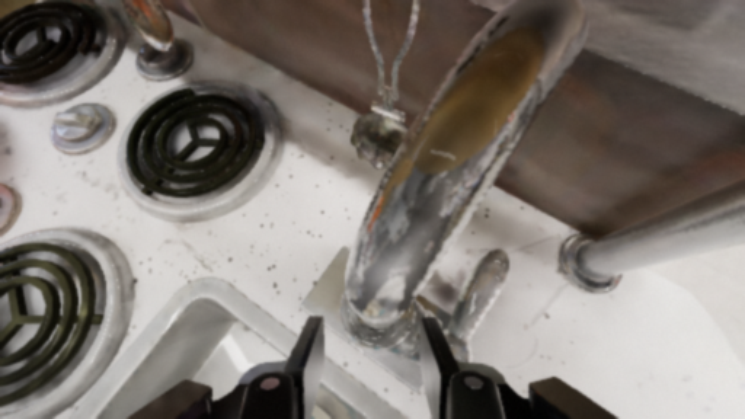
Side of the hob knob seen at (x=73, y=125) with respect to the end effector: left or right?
Left.
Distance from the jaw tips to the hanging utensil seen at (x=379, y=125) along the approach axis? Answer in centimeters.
6.5 centimeters.
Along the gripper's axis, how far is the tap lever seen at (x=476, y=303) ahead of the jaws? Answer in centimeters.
4.3 centimeters.
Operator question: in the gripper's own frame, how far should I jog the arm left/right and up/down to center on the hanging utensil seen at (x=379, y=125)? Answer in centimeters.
Right: 0.4 centimeters, up: 9.3 centimeters.
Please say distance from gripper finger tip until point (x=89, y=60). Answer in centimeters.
37.8 centimeters.
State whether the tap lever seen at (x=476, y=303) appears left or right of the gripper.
Right.
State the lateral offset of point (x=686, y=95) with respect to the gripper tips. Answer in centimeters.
Right: 12.8 centimeters.
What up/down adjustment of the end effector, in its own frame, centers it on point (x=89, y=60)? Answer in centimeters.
Up: 17.3 centimeters.
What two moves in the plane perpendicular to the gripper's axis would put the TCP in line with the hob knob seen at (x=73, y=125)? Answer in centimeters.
Left: 25.2 centimeters, up: 10.5 centimeters.
